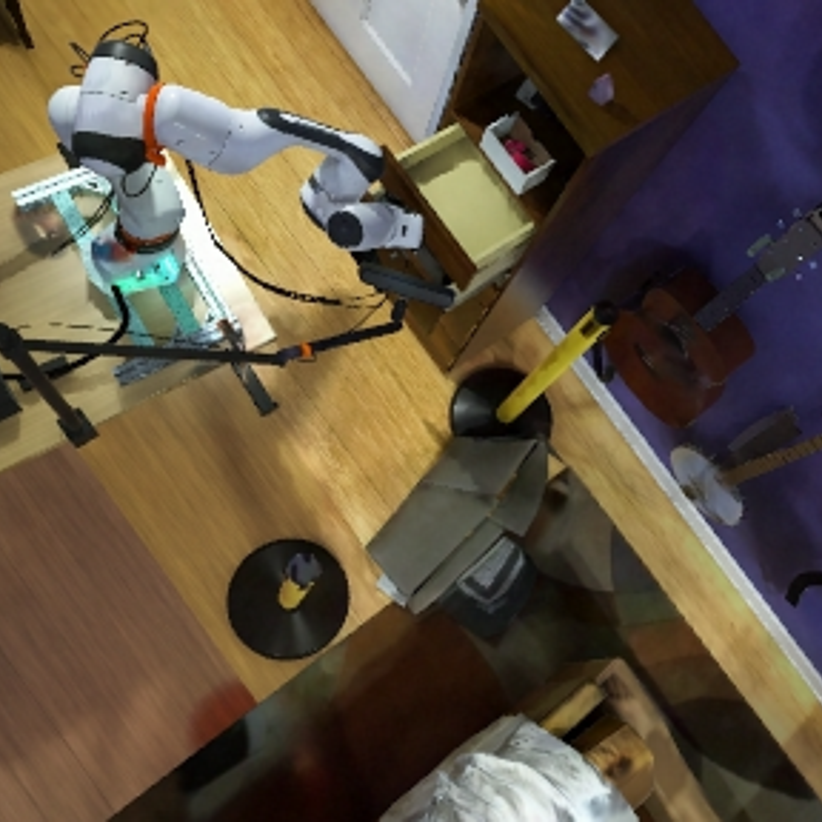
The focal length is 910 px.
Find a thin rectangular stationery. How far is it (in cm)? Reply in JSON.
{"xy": [592, 41], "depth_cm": 175.6}
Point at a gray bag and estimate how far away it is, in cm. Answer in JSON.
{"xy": [455, 506], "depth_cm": 287.5}
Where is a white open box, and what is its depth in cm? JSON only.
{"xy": [495, 141], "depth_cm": 200.1}
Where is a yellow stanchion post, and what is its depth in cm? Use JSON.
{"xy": [303, 615], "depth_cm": 270.6}
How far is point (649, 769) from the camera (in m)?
2.128
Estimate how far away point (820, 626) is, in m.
2.900
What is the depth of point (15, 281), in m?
2.069
